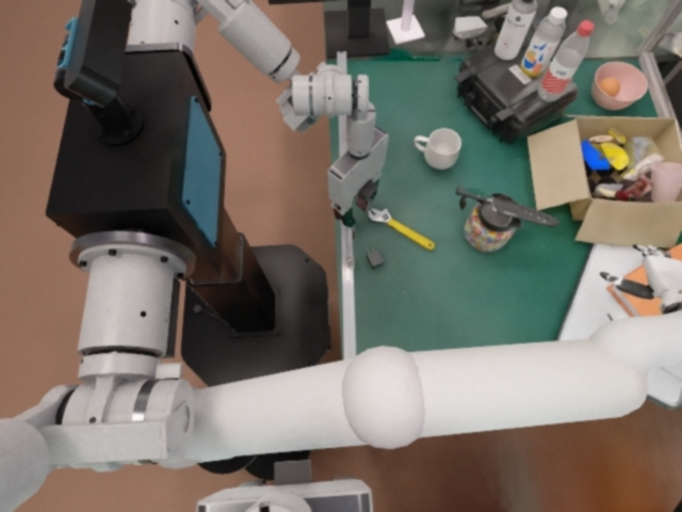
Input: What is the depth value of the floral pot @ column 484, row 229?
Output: I'd estimate 1127 millimeters.
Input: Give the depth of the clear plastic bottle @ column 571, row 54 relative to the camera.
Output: That's 1090 millimeters.
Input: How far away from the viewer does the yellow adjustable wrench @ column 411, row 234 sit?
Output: 1224 millimeters or so.
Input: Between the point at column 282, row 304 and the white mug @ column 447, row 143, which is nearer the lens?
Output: It looks like the white mug @ column 447, row 143 is nearer.
